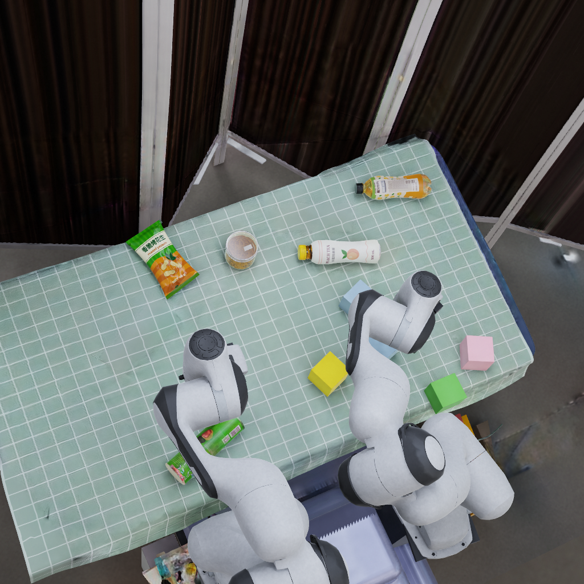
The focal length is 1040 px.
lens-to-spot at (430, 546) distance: 8.2 feet
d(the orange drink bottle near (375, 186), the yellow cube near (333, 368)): 1.8 feet
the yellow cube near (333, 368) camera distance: 8.5 feet
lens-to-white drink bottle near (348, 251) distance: 9.0 feet
